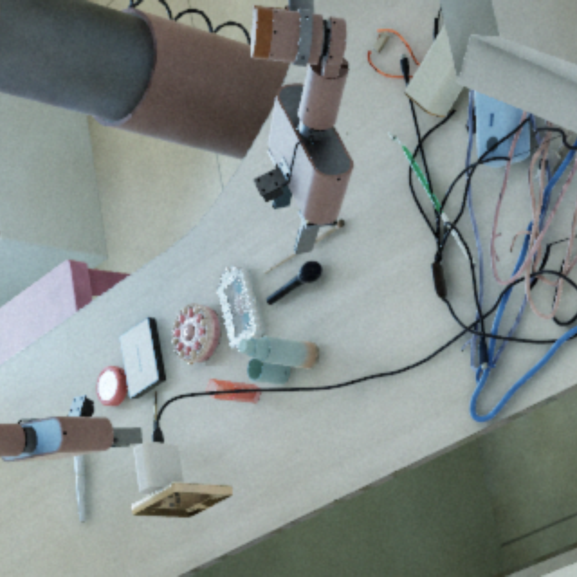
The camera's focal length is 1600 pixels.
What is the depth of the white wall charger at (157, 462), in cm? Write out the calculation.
Actual size ≈ 5.5 cm
Opposite edges: (155, 441), (161, 488)
Apparent size = √((161 − 155)² + (488 − 441)²) = 47 px
Distance = focal length × actual size ÷ apparent size = 1600 × 5.5 ÷ 47 = 187.2 cm
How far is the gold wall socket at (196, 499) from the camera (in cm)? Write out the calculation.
Actual size ≈ 10.1 cm
Opposite edges: (142, 499), (227, 499)
Apparent size = 227 − 142 = 85 px
Distance = focal length × actual size ÷ apparent size = 1600 × 10.1 ÷ 85 = 190.1 cm
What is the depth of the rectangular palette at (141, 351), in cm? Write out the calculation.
Actual size ≈ 10.1 cm
Opposite edges: (137, 324), (148, 391)
Apparent size = √((148 − 137)² + (391 − 324)²) = 68 px
Distance = focal length × actual size ÷ apparent size = 1600 × 10.1 ÷ 68 = 237.6 cm
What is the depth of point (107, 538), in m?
2.305
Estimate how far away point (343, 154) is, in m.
1.784
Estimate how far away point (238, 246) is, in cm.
218.8
